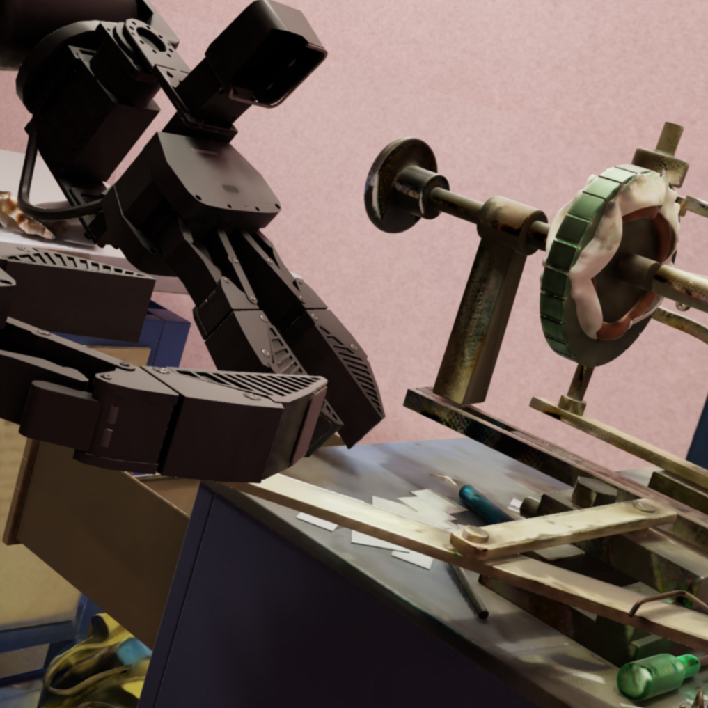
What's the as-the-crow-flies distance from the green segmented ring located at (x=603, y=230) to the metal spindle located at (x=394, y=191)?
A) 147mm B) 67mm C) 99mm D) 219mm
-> A
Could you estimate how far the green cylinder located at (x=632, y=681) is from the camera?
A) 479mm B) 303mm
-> A
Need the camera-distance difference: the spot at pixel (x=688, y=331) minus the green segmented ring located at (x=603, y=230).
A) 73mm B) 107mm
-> B
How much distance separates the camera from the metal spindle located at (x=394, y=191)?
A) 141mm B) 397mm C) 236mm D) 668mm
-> D
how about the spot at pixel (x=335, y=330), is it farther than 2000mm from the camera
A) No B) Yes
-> A
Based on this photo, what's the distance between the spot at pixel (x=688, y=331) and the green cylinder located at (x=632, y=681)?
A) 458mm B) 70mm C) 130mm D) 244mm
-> D
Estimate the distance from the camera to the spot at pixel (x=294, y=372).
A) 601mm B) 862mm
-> A
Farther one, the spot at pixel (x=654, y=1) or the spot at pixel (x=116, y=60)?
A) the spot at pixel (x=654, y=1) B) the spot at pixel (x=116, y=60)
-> A
